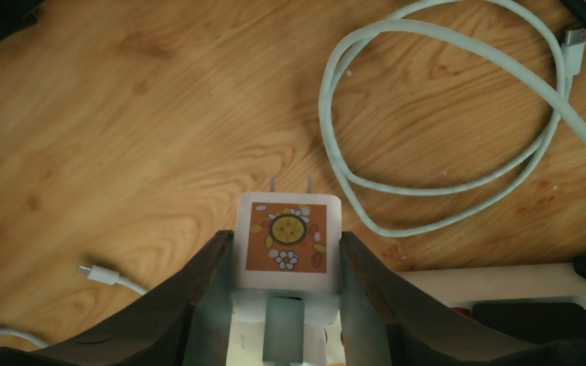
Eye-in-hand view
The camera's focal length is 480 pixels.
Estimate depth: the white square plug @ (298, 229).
The white square plug @ (298, 229) is at a depth of 13.9 cm.
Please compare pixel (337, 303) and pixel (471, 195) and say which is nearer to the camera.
Of pixel (337, 303) and pixel (471, 195), the shallower in depth is pixel (337, 303).
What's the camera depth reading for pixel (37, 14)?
Along the camera's viewing axis, pixel (37, 14) is 21.8 cm out.
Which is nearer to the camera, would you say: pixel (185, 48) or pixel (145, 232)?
Depth-wise, of pixel (185, 48) and pixel (145, 232), the nearer is pixel (185, 48).
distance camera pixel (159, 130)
The distance between the lens and pixel (159, 130) is 24.6 cm.
